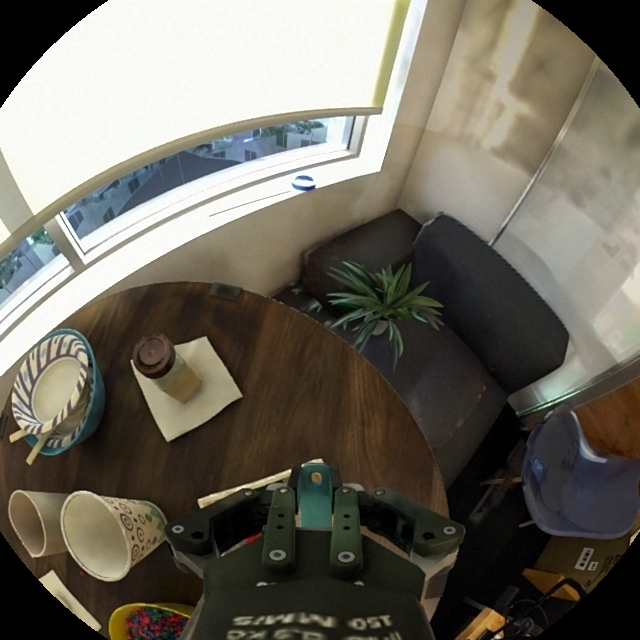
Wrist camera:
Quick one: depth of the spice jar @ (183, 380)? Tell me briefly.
25.7 centimeters or so.
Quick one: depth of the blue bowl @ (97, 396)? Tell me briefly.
23.3 centimeters or so.
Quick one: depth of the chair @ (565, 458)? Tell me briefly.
85.4 centimeters or so.
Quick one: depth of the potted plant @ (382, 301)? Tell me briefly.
101.8 centimeters or so.
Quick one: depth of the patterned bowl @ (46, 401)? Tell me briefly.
20.9 centimeters or so.
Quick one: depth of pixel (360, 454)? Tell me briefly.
29.5 centimeters or so.
